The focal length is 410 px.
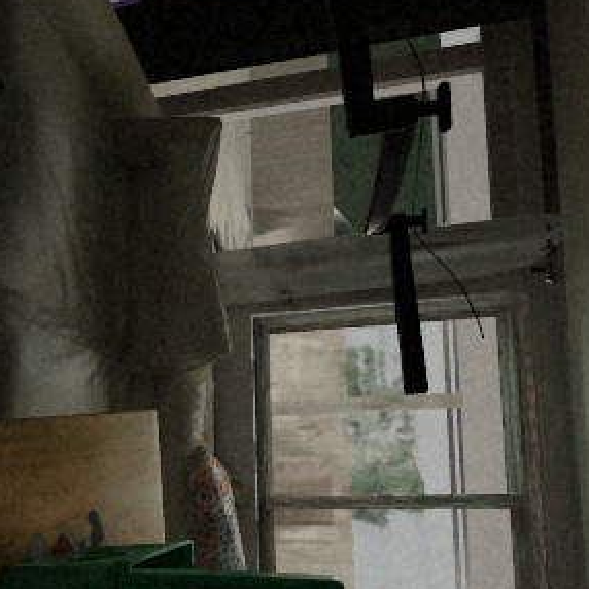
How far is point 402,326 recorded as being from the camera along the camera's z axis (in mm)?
560

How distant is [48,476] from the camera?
0.17m

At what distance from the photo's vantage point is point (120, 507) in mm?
228

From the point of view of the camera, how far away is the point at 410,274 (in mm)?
598

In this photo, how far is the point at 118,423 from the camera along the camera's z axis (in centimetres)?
24.9
